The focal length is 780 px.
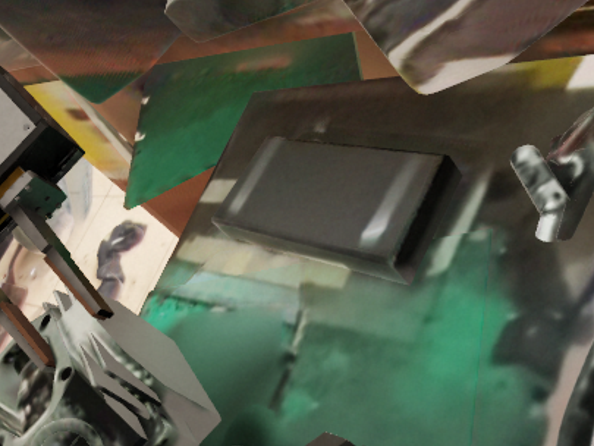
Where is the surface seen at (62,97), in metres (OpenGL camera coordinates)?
(-0.273, 0.146, -0.893)

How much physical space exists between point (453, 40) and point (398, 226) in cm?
11.9

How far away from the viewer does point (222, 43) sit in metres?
0.575

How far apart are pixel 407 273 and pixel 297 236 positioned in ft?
0.252

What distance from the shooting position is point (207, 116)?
860 mm

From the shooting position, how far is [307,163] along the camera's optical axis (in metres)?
0.527

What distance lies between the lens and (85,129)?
0.920 metres

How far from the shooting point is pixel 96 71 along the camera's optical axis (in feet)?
1.856

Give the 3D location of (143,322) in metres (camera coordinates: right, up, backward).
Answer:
(-0.095, -0.061, -0.474)

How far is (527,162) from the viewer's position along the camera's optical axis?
43.7cm

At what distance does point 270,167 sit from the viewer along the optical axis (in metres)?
0.545

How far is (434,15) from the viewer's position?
382mm

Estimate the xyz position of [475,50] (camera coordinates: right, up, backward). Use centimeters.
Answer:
(8.2, 8.0, -37.7)

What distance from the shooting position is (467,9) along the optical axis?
1.218 ft
